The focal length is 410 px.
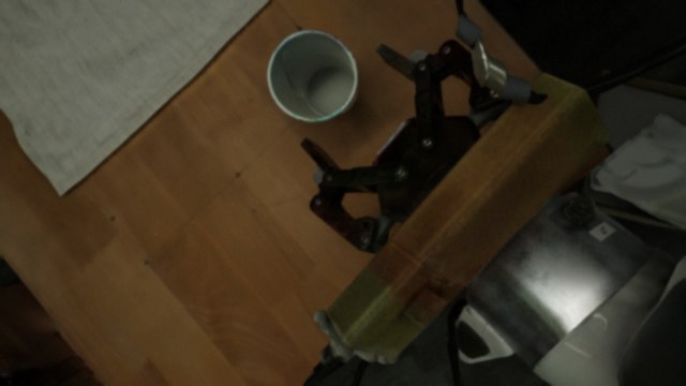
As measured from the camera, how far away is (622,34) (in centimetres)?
113.3

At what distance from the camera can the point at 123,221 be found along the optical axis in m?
0.473

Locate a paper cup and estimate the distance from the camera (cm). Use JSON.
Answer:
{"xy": [297, 64], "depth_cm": 37.4}

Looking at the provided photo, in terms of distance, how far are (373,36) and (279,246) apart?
24.0 cm

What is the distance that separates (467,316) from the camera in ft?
0.787

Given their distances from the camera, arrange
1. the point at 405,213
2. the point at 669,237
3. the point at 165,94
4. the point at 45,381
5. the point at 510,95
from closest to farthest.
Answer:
1. the point at 510,95
2. the point at 405,213
3. the point at 165,94
4. the point at 45,381
5. the point at 669,237

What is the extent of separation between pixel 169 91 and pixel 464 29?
38.0cm

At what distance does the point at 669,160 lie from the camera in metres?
0.873

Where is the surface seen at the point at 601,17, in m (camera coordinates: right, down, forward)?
(0.724, -0.490, 1.138)

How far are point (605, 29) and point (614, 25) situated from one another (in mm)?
26

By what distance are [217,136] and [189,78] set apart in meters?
0.068

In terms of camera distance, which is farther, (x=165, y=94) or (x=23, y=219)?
(x=23, y=219)

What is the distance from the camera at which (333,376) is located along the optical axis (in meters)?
1.342

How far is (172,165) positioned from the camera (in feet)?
1.502

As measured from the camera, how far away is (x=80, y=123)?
18.48 inches

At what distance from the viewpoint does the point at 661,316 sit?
0.132m

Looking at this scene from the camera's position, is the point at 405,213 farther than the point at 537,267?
Yes

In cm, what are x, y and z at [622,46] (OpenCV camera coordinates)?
(77.9, -40.8, 113.5)
